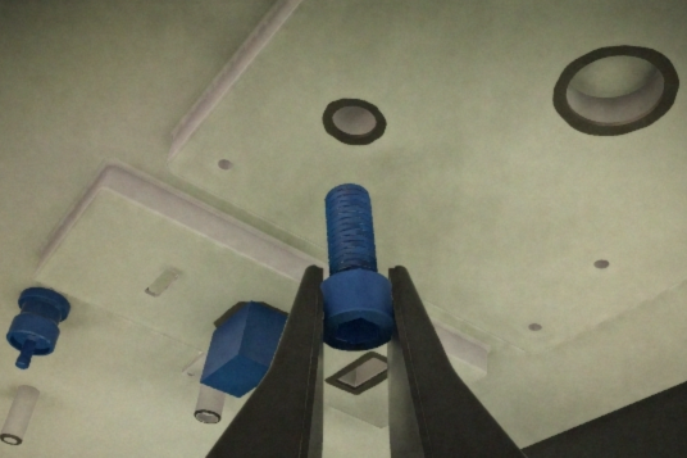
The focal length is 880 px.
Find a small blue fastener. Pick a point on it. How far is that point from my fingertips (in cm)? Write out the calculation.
Where the fingertips would meet: pixel (358, 293), depth ≈ 15.4 cm
Small blue fastener: pixel (365, 317), depth ≈ 13.9 cm
Ahead = object depth − fingertip depth = 13.9 − 15.4 = -1.5 cm
Right of the fingertips ≈ 0.1 cm
Down from the fingertips ≈ 0.3 cm
Straight-line distance = √(ahead² + right² + down²) = √((-1.5)² + 0.1² + 0.3²) = 1.5 cm
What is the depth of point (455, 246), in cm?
20.2
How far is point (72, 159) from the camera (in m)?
0.21
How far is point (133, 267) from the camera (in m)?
0.22
